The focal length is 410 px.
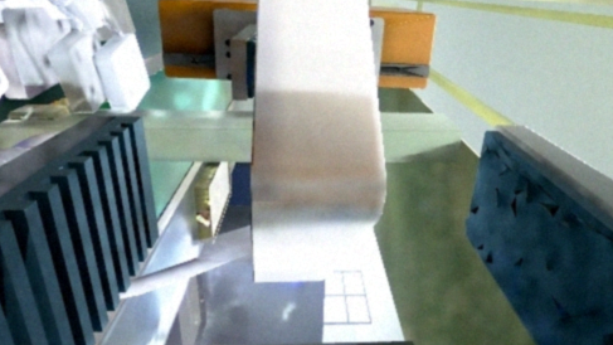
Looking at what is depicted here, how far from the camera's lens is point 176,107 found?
1.310 m

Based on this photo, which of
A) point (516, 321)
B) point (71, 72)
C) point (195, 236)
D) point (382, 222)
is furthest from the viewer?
point (195, 236)

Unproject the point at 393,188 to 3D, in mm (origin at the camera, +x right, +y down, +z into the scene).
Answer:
(205, 37, 960)

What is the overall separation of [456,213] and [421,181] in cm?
17.6

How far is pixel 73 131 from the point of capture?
65 mm

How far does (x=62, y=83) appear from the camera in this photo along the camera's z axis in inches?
22.06

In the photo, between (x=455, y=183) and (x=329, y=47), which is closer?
(x=329, y=47)

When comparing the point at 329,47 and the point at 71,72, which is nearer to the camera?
the point at 329,47

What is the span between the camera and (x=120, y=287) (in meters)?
0.067

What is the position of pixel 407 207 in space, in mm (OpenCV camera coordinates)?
(206, 70, 832)

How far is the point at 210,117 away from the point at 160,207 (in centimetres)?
67.8

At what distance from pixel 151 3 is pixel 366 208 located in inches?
45.11

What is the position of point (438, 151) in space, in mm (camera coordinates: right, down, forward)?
(182, -29, 557)

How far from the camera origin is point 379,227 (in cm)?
112.5

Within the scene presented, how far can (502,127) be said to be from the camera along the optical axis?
7.2 centimetres

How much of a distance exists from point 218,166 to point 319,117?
163.9cm

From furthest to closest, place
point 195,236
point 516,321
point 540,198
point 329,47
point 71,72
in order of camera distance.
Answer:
point 195,236
point 71,72
point 516,321
point 329,47
point 540,198

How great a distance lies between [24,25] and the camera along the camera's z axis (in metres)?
0.510

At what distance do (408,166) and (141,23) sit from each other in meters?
0.711

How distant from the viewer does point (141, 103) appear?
102.8 cm

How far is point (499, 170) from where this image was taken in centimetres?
6.6

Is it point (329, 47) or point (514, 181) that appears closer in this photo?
point (514, 181)

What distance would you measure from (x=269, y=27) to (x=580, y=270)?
75 mm
